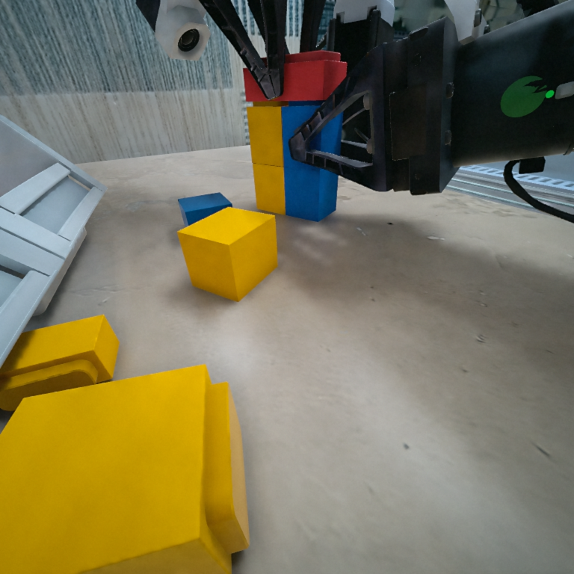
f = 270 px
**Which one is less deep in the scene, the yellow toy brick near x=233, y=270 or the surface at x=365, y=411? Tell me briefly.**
That would be the surface at x=365, y=411.

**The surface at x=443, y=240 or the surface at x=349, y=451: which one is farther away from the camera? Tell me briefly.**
The surface at x=443, y=240 is the more distant one.

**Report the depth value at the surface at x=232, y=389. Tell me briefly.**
9.4 centimeters.

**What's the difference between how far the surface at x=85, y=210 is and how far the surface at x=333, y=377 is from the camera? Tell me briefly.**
Estimated 5.7 centimeters.

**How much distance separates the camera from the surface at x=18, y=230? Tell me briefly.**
Around 10.4 centimeters.

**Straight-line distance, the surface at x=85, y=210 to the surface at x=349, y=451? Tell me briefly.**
approx 18.0 centimeters

